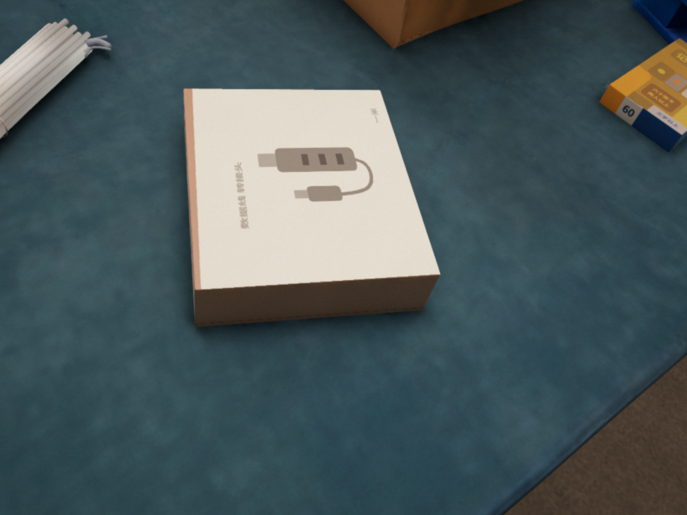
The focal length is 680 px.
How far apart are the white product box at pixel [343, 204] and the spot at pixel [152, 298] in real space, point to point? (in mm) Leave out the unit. 156
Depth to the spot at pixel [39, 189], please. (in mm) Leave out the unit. 539
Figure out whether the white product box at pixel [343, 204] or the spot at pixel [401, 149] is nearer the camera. white product box at pixel [343, 204]
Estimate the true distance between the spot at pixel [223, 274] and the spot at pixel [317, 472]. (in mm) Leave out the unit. 144
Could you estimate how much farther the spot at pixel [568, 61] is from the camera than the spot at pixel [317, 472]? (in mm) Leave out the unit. 319
